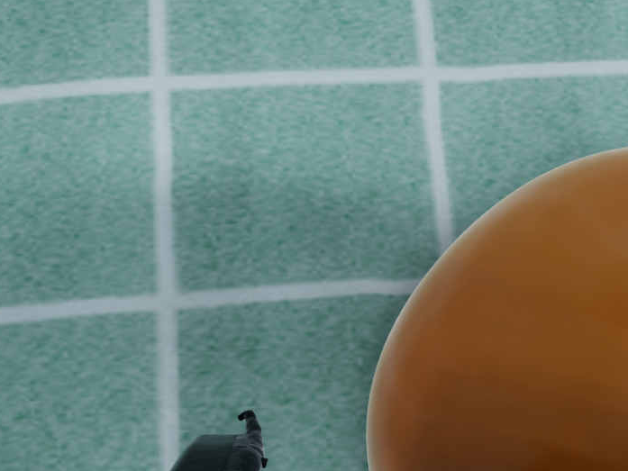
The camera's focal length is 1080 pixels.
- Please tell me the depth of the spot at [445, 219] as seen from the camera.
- 7.3 in.
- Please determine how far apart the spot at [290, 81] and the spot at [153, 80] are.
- 0.9 in.
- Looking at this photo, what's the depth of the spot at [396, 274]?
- 7.2 in.
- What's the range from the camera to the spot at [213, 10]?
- 7.7 in.
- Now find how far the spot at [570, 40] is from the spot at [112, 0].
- 3.3 in.
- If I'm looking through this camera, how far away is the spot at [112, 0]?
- 7.7 in.
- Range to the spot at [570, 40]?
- 7.7 in.
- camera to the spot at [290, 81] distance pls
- 7.6 in.
